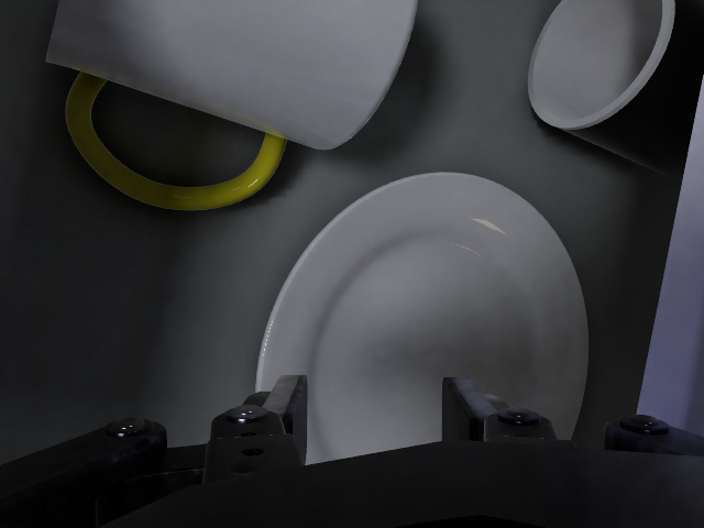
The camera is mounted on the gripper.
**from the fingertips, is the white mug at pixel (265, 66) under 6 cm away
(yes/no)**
No.

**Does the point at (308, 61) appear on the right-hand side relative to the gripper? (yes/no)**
No.

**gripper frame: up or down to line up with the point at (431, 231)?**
up

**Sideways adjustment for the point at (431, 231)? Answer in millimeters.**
right 32

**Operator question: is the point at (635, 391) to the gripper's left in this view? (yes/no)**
No.

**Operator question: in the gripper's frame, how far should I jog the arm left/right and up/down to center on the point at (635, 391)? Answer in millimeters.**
right 172 / down 52

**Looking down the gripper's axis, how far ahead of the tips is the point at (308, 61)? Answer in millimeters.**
38

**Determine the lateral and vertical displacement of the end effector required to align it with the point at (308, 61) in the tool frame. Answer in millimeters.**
left 18 / up 98

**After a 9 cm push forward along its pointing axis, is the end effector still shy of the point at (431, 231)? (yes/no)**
Yes.

